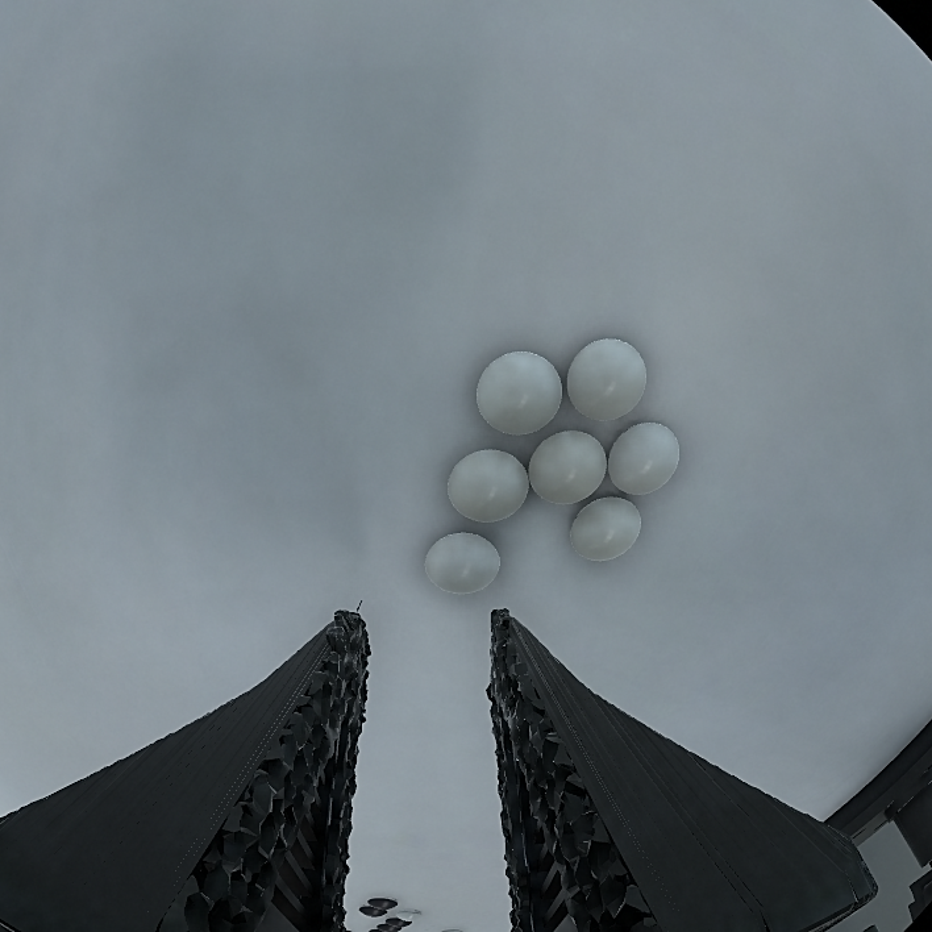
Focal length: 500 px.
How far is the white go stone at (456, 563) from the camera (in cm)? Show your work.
Real size ≈ 1.7 cm
Edge pixels: (425, 563), (500, 563)
Size in pixels = 500 - 425 = 75 px
Distance = focal length × real size / size in pixels = 500 × 1.7 / 75 = 11.3 cm
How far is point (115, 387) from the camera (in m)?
0.096
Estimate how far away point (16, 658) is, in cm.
12.9
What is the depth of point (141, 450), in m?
0.102
